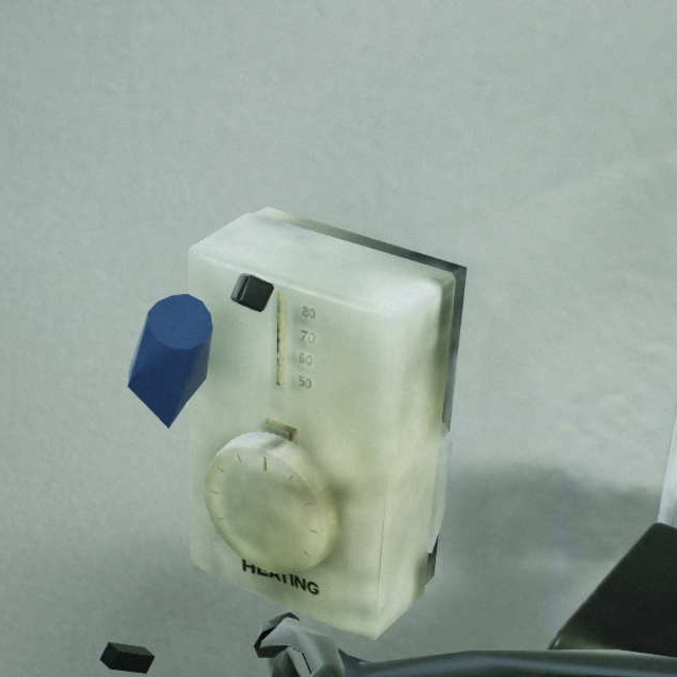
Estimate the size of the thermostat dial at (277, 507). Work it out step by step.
True size ≈ 4.4 cm
Opposite edges: (220, 450), (326, 557)
Size in pixels = √((326 - 220)² + (557 - 450)²) = 151 px
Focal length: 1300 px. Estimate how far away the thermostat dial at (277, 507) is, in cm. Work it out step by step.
Depth = focal length × true size / size in pixels = 1300 × 4.4 / 151 = 37.9 cm
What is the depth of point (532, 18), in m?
0.339
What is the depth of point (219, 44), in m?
0.383
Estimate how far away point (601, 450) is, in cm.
38.1
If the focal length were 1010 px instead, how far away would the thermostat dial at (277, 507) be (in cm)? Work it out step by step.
Depth = focal length × true size / size in pixels = 1010 × 4.4 / 151 = 29.4 cm
